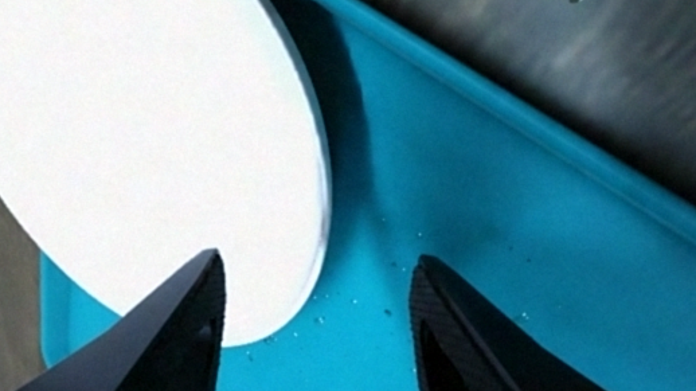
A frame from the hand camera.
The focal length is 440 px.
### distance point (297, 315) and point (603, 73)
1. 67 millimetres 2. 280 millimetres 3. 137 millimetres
3

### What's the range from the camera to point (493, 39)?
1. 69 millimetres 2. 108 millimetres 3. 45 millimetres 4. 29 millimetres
2

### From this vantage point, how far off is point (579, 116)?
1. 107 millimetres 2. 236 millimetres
1

